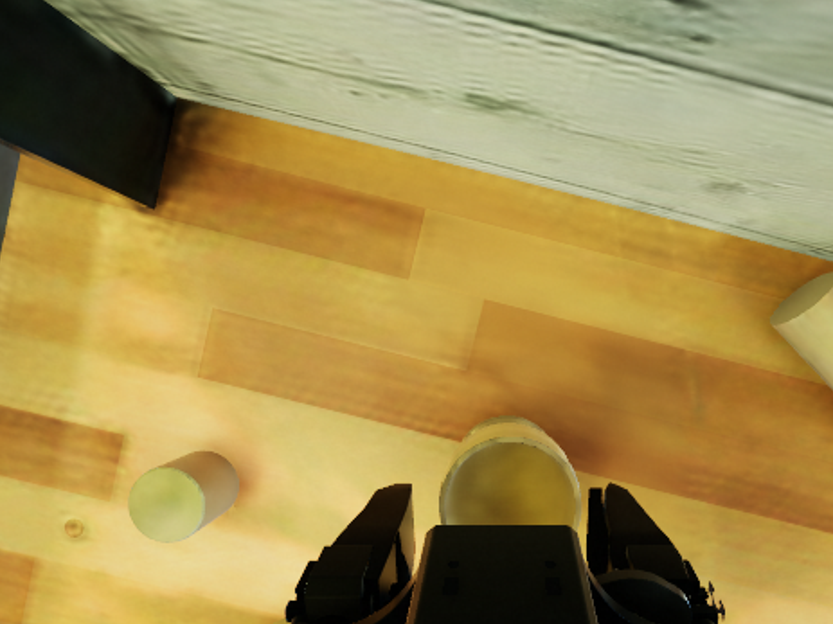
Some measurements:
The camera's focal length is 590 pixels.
You're trying to reach the small cylinder @ (159, 509). Move left or right?
left
What planar move lines the claw up with the point at (51, 2), no forward motion in centimetres?
left by 12.6 cm; up by 14.4 cm
Estimate the sideways and vertical offset of the point at (306, 294) from the gripper's line of sight. Use centimetres.
left by 7.8 cm; up by 5.2 cm
State the lateral offset of the point at (294, 353) with respect to the gripper tips. Use centimetres.
left by 8.4 cm
Distance the end effector must still advance to draw even with the point at (306, 294) in centimetres?
7.9 cm
Let me know the depth of the small cylinder @ (159, 509). Use centimetres.
21.4 cm
